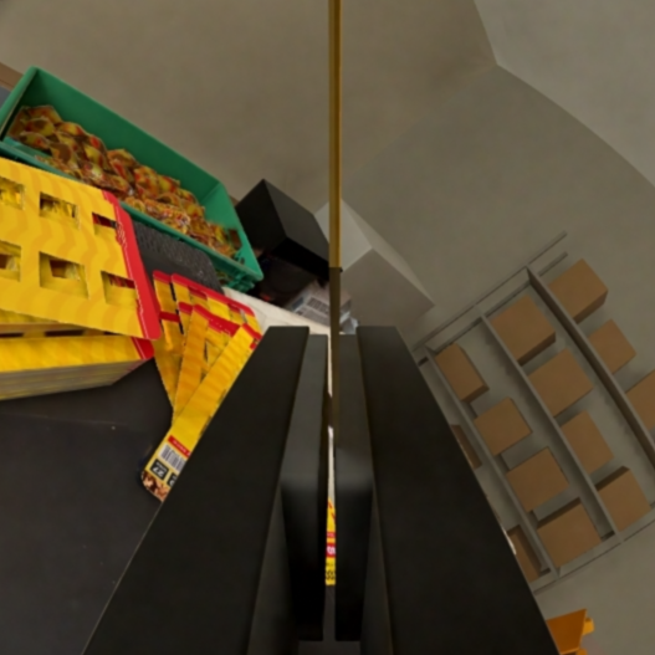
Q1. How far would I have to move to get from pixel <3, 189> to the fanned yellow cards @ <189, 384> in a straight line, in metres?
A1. 0.263 m

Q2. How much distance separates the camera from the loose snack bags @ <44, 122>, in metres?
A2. Maybe 0.596 m.

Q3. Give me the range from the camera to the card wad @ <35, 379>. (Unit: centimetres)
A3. Roughly 23.1 cm.

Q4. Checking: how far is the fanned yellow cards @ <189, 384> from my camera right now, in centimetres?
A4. I'd say 40.5 cm.

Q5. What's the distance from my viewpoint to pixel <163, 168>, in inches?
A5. Somewhere near 36.2 in.

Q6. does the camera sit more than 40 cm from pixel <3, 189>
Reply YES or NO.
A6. NO.

